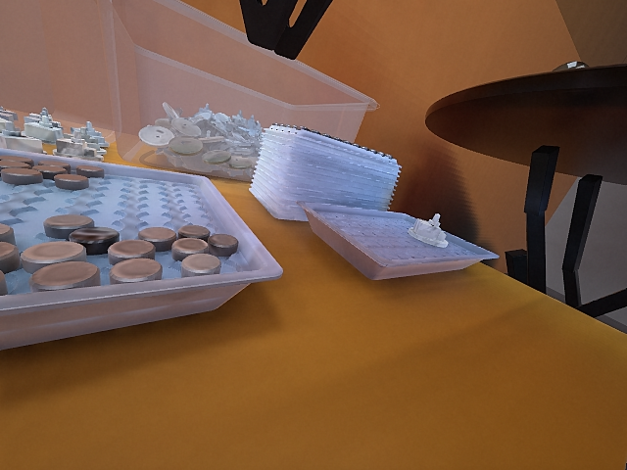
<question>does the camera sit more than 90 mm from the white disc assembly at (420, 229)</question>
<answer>yes</answer>
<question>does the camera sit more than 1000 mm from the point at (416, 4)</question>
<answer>no</answer>
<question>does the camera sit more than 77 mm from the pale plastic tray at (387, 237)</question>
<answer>yes</answer>
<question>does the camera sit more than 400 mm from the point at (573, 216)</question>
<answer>yes</answer>
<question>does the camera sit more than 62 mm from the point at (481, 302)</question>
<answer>yes</answer>
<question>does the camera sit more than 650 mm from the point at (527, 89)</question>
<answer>no</answer>
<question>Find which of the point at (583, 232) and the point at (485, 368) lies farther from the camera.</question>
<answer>the point at (583, 232)</answer>
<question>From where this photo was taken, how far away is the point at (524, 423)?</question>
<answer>approximately 71 mm</answer>
